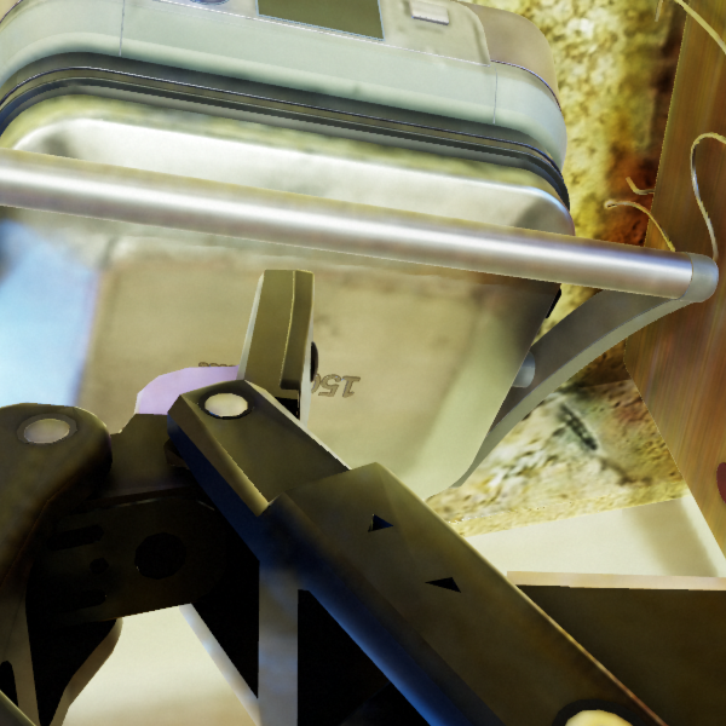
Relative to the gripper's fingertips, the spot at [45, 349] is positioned seven inches left, six inches down and twelve inches forward.
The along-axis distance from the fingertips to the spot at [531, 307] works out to fourteen inches.
